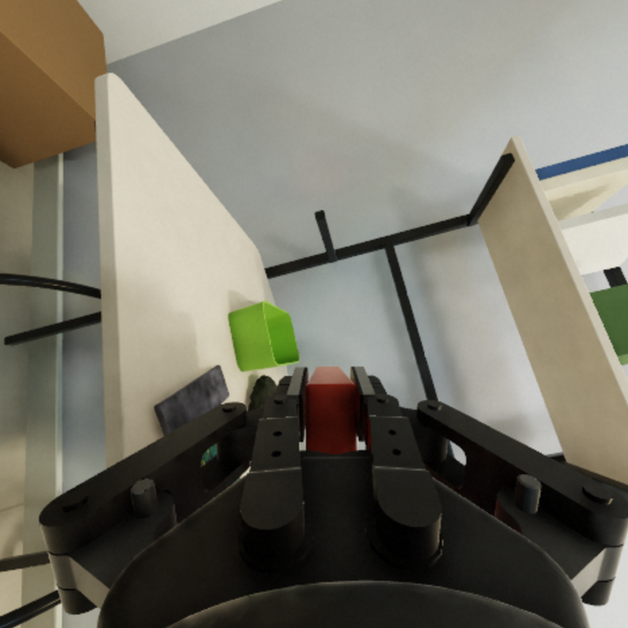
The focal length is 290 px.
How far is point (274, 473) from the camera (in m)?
0.06
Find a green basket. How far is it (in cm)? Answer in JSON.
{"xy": [255, 325], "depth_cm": 41.3}
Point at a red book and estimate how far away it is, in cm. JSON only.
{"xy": [325, 426], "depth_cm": 13.0}
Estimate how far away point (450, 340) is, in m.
0.66
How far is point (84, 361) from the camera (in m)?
0.79
